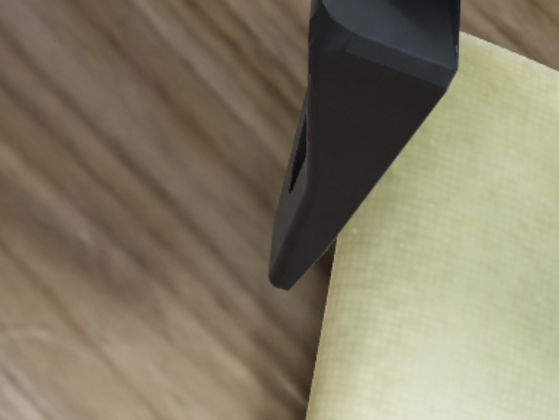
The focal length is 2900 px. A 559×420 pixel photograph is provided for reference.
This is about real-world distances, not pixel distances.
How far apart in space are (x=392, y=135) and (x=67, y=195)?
89 mm

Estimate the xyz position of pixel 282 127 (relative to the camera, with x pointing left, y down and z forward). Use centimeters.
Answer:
(0.0, -1.4, 49.4)

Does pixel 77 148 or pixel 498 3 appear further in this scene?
pixel 498 3

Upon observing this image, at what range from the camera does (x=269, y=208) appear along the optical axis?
19.11 inches

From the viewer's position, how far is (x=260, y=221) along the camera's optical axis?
1.586 feet

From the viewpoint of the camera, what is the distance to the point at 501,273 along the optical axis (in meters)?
0.471

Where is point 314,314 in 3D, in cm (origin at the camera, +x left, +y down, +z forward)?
(-0.6, 1.7, 47.9)

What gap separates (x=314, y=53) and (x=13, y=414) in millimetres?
95

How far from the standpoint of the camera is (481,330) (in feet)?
1.526

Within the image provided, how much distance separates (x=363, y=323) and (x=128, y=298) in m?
0.039

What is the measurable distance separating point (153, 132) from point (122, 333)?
39 millimetres

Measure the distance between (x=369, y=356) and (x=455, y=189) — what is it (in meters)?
0.035

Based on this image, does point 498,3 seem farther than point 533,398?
Yes

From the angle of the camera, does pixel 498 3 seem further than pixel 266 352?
Yes

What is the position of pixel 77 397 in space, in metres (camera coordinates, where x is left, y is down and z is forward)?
(0.032, 0.029, 0.455)

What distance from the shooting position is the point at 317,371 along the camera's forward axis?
1.506 feet

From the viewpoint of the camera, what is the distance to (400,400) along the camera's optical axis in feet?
1.490

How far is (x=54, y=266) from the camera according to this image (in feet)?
1.526

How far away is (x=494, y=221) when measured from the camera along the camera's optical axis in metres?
0.476

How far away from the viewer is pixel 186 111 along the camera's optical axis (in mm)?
489
